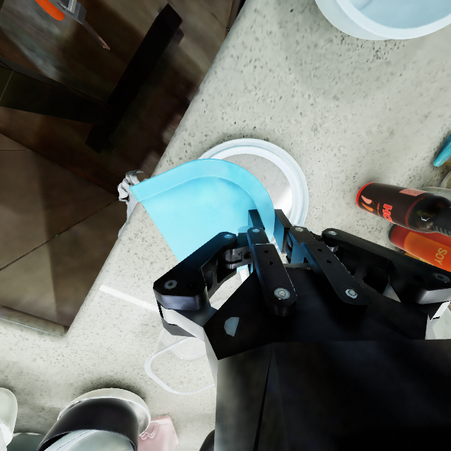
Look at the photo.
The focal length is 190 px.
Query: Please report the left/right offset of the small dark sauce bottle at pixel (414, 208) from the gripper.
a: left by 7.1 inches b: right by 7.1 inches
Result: b: right by 7.1 inches
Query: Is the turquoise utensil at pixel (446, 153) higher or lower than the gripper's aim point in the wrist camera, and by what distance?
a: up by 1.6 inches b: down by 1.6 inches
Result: a: up by 1.6 inches
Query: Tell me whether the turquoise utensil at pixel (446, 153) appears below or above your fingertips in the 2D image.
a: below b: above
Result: b: above
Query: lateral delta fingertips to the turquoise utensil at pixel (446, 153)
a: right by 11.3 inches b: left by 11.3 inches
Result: a: right by 11.3 inches
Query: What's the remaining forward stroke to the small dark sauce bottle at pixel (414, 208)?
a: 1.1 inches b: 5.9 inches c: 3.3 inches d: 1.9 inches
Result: d: 1.9 inches
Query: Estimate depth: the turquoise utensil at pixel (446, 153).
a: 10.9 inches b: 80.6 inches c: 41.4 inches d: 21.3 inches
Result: a: 10.9 inches
